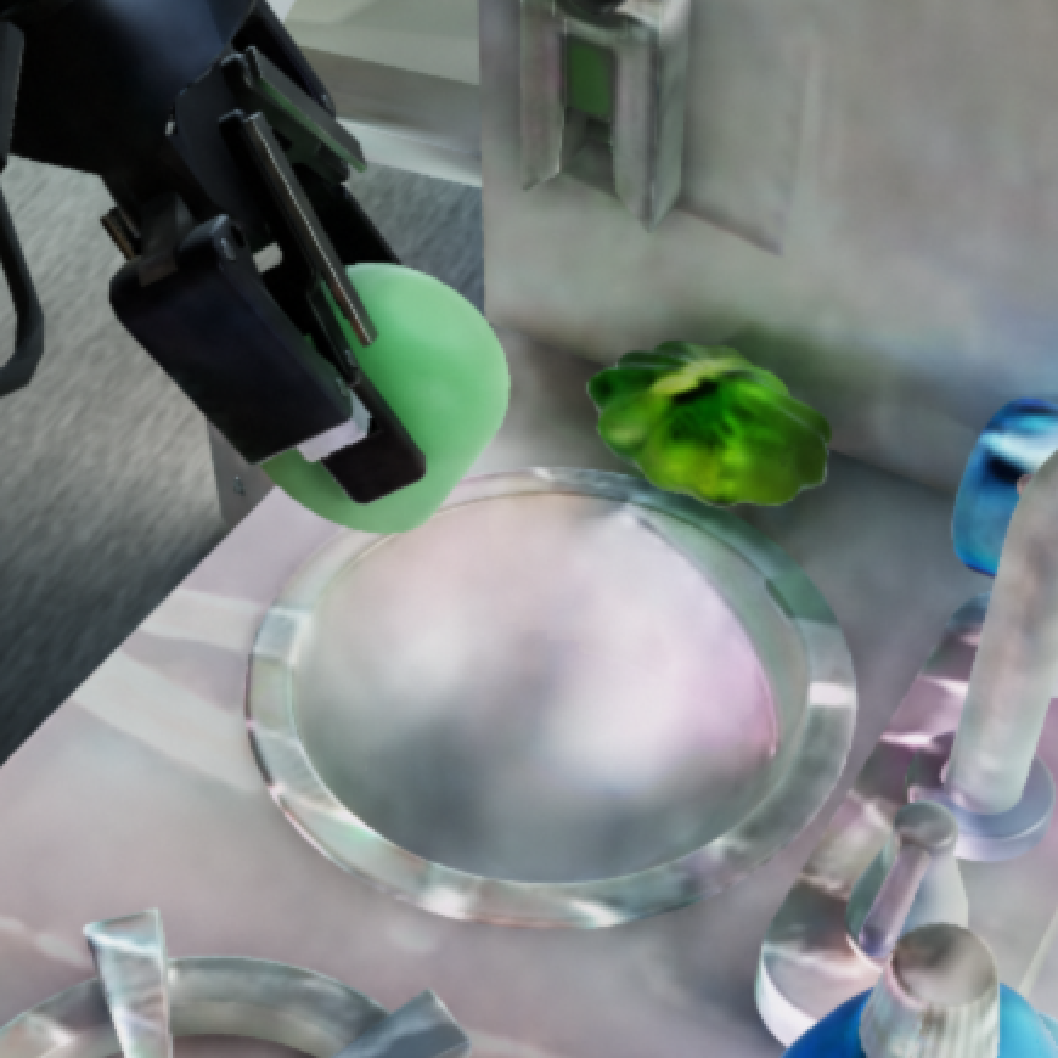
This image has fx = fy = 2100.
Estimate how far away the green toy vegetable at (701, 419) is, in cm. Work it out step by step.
Actual size ≈ 6.9 cm
Opposite edges: (621, 357), (794, 493)
Apparent size = √((794 - 621)² + (493 - 357)²) = 220 px
Distance = focal length × actual size / apparent size = 2100 × 6.9 / 220 = 65.9 cm
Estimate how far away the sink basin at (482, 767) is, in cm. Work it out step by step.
Actual size ≈ 16.7 cm
Opposite edges: (243, 698), (855, 698)
Apparent size = 855 - 243 = 612 px
Distance = focal length × actual size / apparent size = 2100 × 16.7 / 612 = 57.3 cm
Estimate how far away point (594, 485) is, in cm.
63.3
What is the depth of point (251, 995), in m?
0.493
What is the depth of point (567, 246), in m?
0.653
